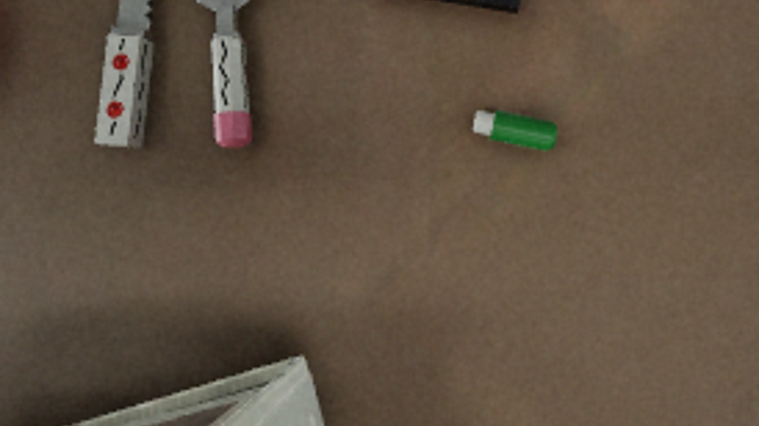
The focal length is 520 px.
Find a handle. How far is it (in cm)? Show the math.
Pixel: (131, 95)
Edge pixels: (118, 146), (131, 36)
Apparent size = √((131 − 118)² + (146 − 36)²) = 111 px
Actual size ≈ 10.2 cm
Distance from the camera = focal length × actual size ÷ apparent size = 520 × 10.2 ÷ 111 = 47.8 cm
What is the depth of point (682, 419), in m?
0.469
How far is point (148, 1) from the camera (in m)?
0.496
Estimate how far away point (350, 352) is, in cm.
47.6
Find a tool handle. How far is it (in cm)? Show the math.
Pixel: (225, 65)
Edge pixels: (227, 36), (232, 110)
Apparent size = √((232 − 227)² + (110 − 36)²) = 74 px
Actual size ≈ 6.8 cm
Distance from the camera = focal length × actual size ÷ apparent size = 520 × 6.8 ÷ 74 = 47.8 cm
